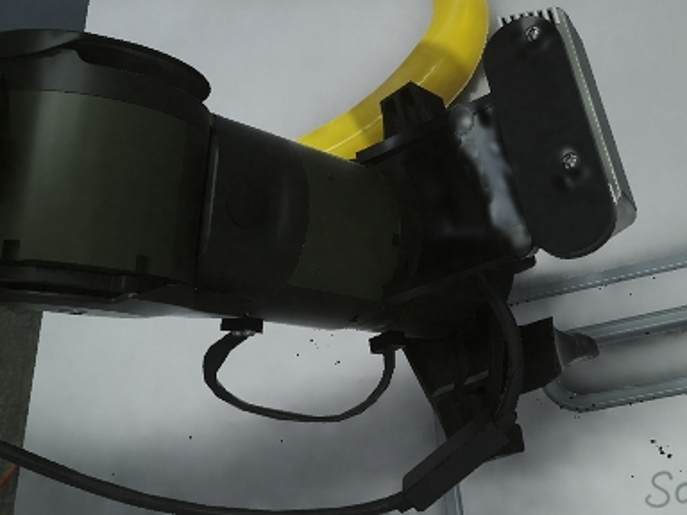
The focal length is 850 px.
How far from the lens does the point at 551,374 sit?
11.59 inches

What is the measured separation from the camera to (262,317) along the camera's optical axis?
9.77 inches

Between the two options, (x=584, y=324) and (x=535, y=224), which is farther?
(x=584, y=324)

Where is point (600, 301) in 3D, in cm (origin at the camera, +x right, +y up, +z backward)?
(12.6, -2.2, -41.3)

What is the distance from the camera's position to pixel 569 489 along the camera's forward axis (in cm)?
38.7

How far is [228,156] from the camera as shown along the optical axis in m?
0.22

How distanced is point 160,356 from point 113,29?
26.5 centimetres

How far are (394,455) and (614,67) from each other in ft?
0.81

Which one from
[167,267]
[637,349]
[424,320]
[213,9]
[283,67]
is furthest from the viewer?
[213,9]

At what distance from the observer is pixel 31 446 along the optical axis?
0.52 m

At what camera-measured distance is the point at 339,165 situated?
9.99 inches

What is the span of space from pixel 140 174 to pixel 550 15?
5.40 inches

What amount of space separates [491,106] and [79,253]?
0.13 m

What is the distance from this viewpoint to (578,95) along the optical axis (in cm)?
24.0

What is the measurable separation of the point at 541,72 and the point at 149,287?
0.424 feet

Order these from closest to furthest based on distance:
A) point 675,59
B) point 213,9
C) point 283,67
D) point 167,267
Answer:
point 167,267 < point 675,59 < point 283,67 < point 213,9

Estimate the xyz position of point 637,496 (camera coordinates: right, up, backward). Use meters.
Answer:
(0.132, -0.107, -0.376)

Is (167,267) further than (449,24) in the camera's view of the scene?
No

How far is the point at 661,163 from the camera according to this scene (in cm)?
44.0

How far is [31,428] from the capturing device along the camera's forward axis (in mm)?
525

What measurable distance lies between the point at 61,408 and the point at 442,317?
32.1 centimetres

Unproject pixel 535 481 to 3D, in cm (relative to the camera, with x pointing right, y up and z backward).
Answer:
(9.0, -10.5, -39.4)

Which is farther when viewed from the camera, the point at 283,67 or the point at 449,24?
the point at 283,67
